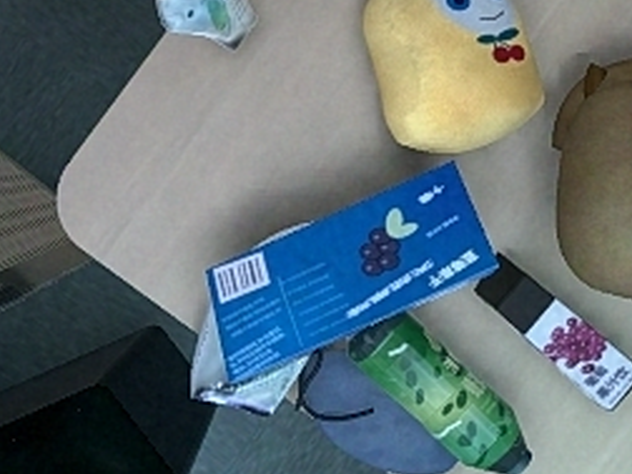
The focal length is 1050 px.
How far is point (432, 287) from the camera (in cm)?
85.3
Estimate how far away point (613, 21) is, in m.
0.950
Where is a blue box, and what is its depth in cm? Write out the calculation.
Location: (269, 309)
Opposite edges: (218, 326), (476, 215)
Apparent size = sqrt((476 - 218)**2 + (326 - 215)**2) = 281 px
Physical size ~ 22.6 cm
Depth = focal length * physical size / apparent size = 1050 * 22.6 / 281 = 84.4 cm
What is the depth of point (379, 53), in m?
0.899
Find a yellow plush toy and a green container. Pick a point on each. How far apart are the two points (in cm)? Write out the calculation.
Yellow plush toy: at (467, 99), depth ~ 87.6 cm
Green container: at (440, 410), depth ~ 88.0 cm
Offset across the image ~ 26.1 cm
Depth offset = 88.0 - 87.6 = 0.4 cm
Straight-line distance = sqrt(offset across the image**2 + depth offset**2) = sqrt(26.1**2 + 0.4**2) = 26.1 cm
